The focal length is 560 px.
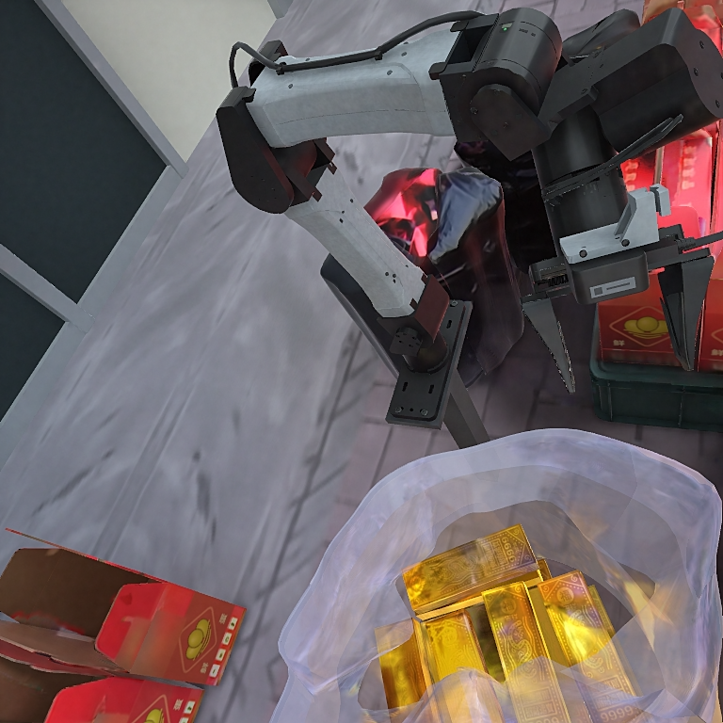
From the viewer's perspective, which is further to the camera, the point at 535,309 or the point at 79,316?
the point at 79,316

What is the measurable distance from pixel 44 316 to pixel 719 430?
1.81 m

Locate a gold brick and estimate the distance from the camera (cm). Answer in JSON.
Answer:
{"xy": [527, 640], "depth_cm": 73.0}

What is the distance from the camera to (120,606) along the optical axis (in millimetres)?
837

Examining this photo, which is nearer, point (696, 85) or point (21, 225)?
point (696, 85)

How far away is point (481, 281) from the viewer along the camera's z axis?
1.05 m

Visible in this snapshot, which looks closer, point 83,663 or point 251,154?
point 251,154

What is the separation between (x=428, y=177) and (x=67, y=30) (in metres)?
1.41

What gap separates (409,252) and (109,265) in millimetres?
1350

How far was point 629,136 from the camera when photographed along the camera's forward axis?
0.37 meters

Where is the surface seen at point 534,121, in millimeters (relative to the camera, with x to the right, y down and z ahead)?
(115, -160, 371)

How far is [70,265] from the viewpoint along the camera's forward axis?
1.80 meters

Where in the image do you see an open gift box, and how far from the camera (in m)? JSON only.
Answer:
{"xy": [55, 602], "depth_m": 1.032}

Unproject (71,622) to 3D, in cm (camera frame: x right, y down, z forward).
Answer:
(-55.5, 49.9, 106.4)

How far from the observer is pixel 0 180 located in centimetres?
160.1

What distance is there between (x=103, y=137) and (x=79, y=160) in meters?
0.13

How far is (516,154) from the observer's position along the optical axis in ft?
1.31

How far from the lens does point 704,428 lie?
1.03 metres

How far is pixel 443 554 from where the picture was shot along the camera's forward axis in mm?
834
